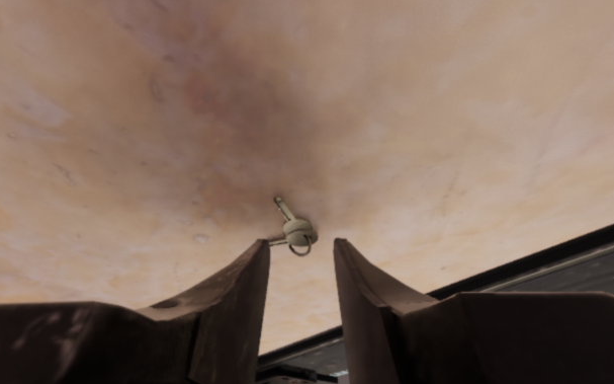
Prompt: What's the distance from my viewpoint to the silver keys at [294, 227] (cm)? Roughly is fine. Tell me briefly.
Response: 15 cm from the camera.

Prompt: Say whether pixel [503, 259] sits closer to the lens than pixel [1, 174] does. Reply YES or NO.
Response: NO.

Prompt: Measured from the camera, is pixel [347, 150] farther than pixel [197, 295]? Reply YES or NO.
Response: YES.

Prompt: How far off is pixel [24, 340] from whoever took this picture (cm)? Roughly is fine. Tell me briefly.
Response: Maybe 3 cm.

Prompt: What's the camera depth reading for pixel [331, 221] (cm)? Roughly is fine. Tell me briefly.
Response: Roughly 15 cm.

